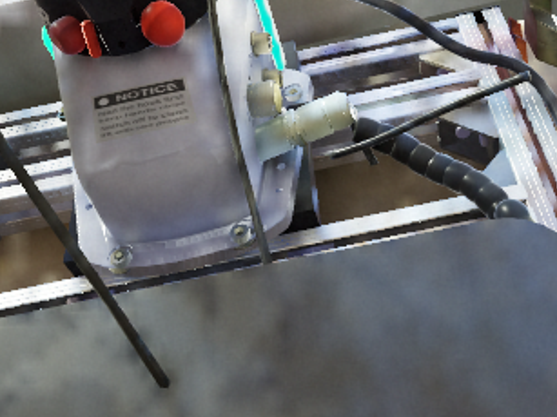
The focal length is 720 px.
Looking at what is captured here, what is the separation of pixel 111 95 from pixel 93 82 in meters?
0.01

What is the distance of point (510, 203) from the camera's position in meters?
0.41

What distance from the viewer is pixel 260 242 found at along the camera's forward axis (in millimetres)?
411

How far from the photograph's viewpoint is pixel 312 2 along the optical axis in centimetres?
80.3

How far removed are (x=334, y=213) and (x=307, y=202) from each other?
0.225 ft

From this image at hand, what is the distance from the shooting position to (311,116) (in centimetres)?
46.8

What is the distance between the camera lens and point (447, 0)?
807mm

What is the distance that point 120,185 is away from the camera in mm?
442

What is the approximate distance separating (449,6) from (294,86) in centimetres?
35.8

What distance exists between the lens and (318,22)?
82.2 cm

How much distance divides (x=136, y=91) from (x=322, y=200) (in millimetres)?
171

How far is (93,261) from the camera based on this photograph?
46.9 cm

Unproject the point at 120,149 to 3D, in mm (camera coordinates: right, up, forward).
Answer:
(-92, 34, 438)

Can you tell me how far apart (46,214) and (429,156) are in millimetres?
245

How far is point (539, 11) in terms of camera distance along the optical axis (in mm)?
530

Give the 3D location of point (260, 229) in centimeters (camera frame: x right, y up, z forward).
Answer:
(-1.0, -1.2, 41.4)

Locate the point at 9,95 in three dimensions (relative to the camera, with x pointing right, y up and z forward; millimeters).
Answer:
(-308, 130, 878)
